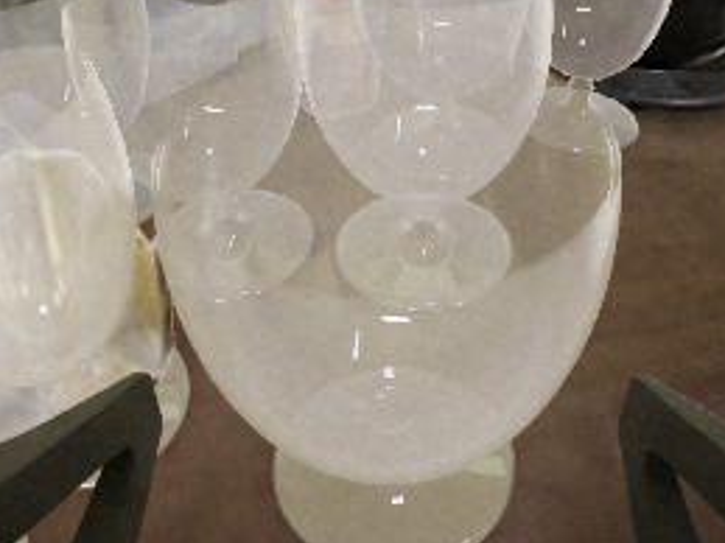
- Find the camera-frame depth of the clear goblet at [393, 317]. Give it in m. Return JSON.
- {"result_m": 0.065}
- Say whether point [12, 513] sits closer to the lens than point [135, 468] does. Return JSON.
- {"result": true}
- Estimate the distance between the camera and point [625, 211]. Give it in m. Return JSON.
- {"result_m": 0.236}
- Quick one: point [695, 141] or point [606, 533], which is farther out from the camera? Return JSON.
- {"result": "point [695, 141]"}
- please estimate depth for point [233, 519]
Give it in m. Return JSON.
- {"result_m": 0.153}
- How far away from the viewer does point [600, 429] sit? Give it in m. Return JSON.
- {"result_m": 0.166}
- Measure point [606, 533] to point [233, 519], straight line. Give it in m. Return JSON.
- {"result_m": 0.099}
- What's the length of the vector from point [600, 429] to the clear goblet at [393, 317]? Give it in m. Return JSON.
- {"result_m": 0.128}
